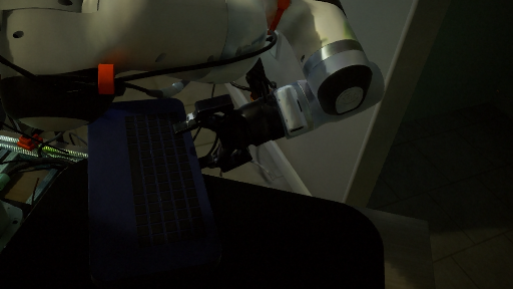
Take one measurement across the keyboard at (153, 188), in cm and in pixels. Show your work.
Real size ≈ 17.0 cm
Edges: (88, 200), (203, 179)
Apparent size = √((203 - 88)² + (200 - 179)²) = 117 px
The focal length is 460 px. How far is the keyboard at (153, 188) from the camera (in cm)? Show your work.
Depth = focal length · real size / apparent size = 460 · 17.0 / 117 = 66.8 cm
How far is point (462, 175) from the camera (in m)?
2.19
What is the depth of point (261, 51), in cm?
50.2
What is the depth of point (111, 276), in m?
0.57
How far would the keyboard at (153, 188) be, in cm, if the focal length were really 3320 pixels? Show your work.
Depth = focal length · real size / apparent size = 3320 · 17.0 / 117 = 482.4 cm
